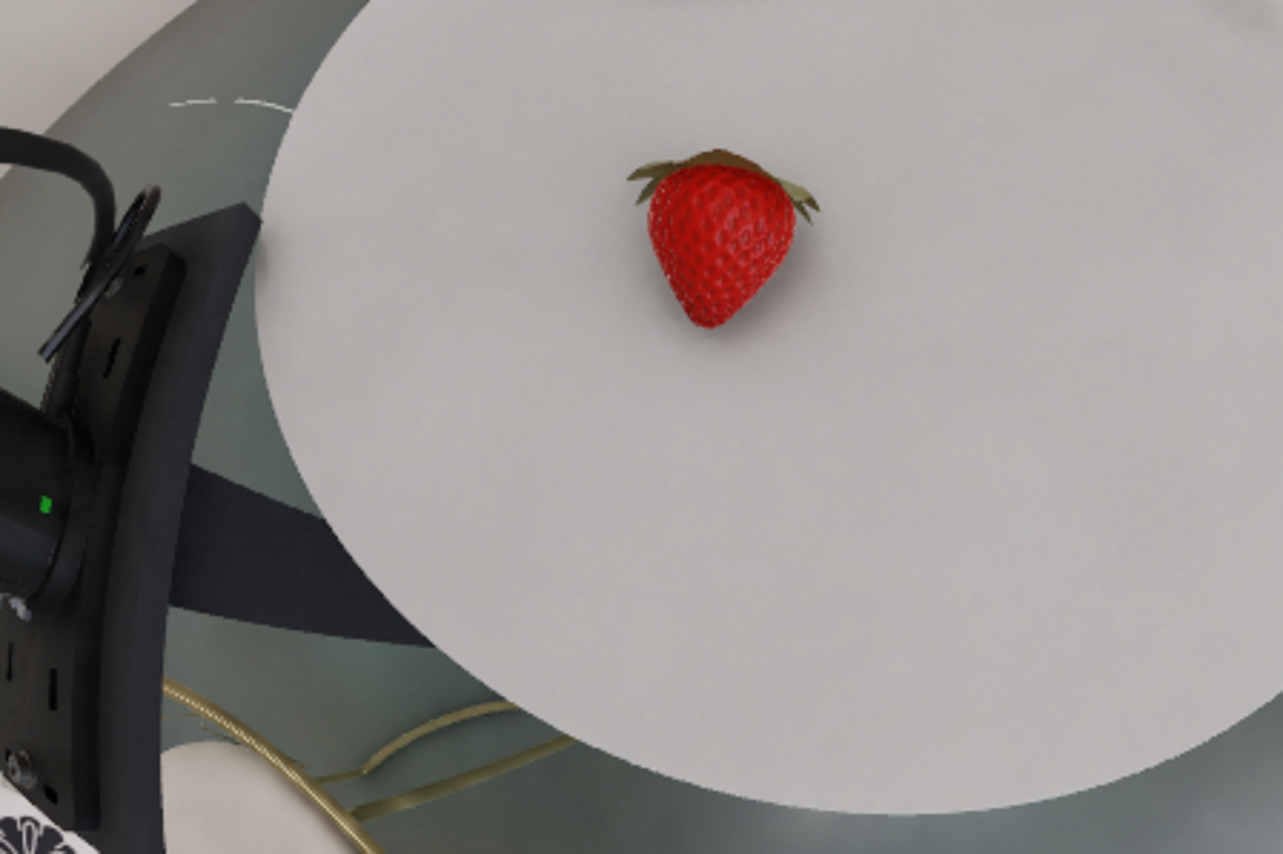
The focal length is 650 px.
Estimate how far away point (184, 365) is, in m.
0.155
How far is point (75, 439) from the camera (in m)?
0.129
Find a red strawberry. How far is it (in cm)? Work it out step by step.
Location: (717, 207)
Edge pixels: (654, 160), (770, 276)
Size in pixels = sqrt((770 - 654)^2 + (276 - 160)^2) = 164 px
Actual size: about 3.6 cm
Distance from the camera = focal length * actual size / size in pixels = 650 * 3.6 / 164 = 14.3 cm
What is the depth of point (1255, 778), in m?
0.514
